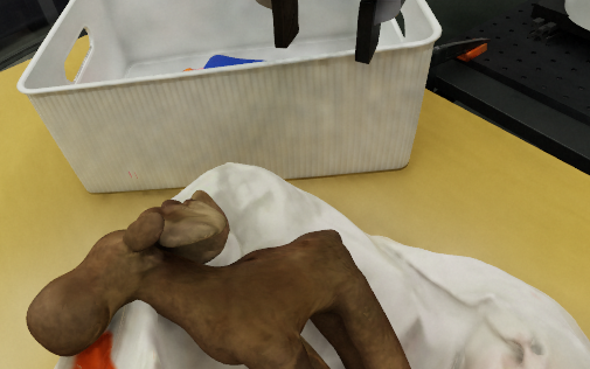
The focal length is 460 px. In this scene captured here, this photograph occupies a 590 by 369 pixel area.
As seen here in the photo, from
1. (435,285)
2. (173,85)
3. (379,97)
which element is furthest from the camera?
(379,97)

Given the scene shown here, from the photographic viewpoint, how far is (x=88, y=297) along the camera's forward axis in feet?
0.703

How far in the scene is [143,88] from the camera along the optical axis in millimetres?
380

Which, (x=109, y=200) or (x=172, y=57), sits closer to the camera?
(x=109, y=200)

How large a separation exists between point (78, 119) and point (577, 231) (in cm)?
45.0

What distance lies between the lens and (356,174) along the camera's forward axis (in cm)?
49.7

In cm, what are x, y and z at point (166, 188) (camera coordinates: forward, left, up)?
(49.4, 14.7, -0.3)

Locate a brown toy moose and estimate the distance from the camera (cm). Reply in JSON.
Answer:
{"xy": [249, 293], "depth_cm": 24.6}

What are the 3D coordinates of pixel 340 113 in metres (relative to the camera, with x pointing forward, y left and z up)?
(0.425, -0.036, 0.067)

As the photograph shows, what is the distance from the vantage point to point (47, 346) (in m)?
0.207

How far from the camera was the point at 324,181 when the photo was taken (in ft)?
1.622

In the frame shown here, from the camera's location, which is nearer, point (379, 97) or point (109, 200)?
point (379, 97)

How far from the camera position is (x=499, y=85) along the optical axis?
614 mm

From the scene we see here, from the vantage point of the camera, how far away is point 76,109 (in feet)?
1.285

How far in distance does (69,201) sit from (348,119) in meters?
0.323

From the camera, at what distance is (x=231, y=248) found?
0.294 metres

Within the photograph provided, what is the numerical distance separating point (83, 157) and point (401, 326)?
1.081ft

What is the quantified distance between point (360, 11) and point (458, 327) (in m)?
0.203
